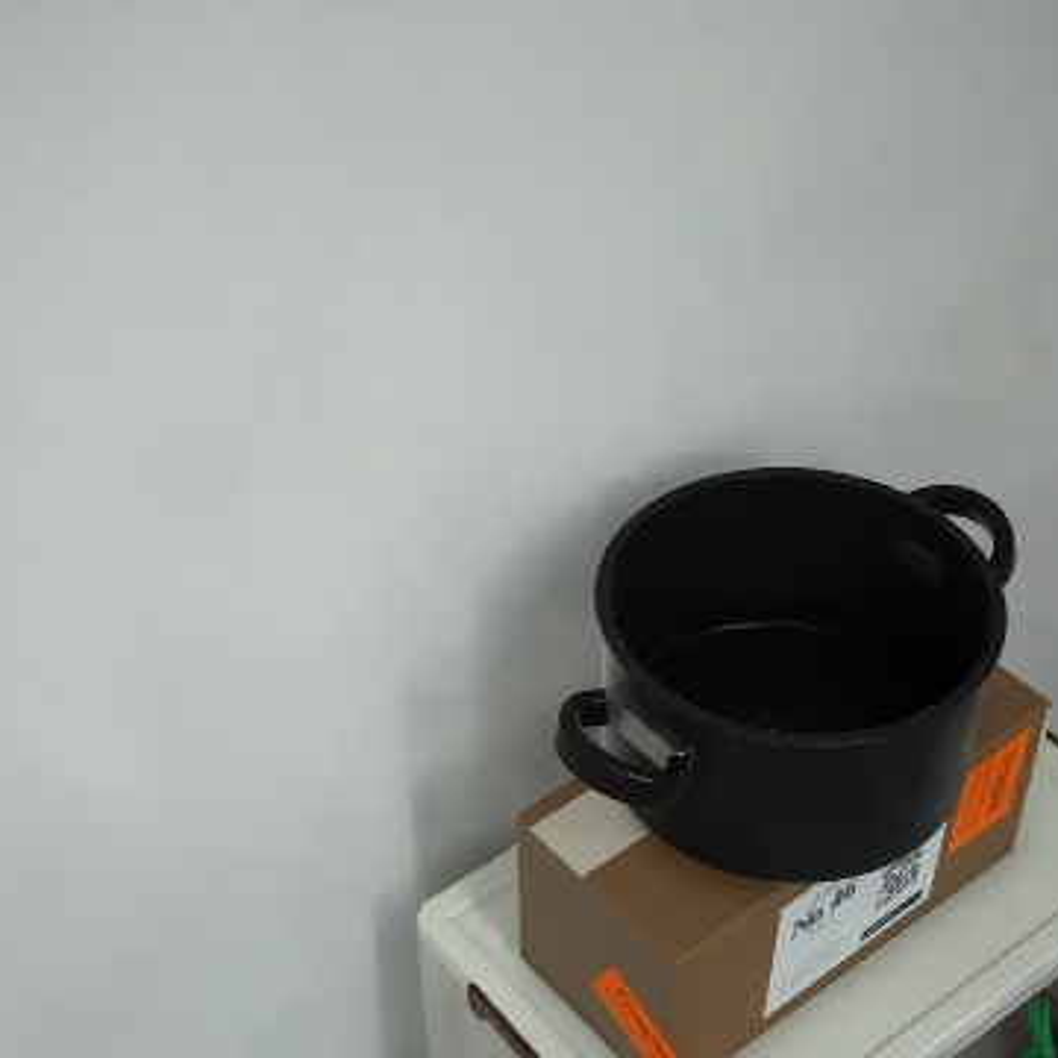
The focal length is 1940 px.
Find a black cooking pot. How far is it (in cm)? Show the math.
Pixel: (765, 665)
Edges: (726, 872), (838, 473)
Apparent span = sqrt((838 - 726)^2 + (872 - 473)^2) = 414 px
Real span ≈ 26.8 cm
Distance = focal length * real span / apparent span = 1940 * 26.8 / 414 = 125.6 cm
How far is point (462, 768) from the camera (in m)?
1.407
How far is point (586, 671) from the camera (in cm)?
142.1
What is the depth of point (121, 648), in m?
1.158
